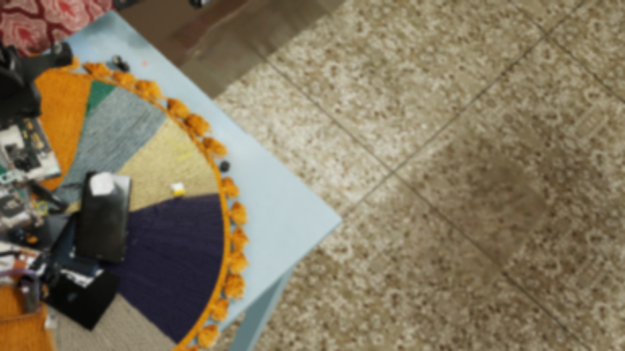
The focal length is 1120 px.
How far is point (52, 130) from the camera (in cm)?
175.5
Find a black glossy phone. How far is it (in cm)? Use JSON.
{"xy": [98, 203], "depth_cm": 171.3}
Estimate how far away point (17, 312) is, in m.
1.61
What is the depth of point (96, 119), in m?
1.79
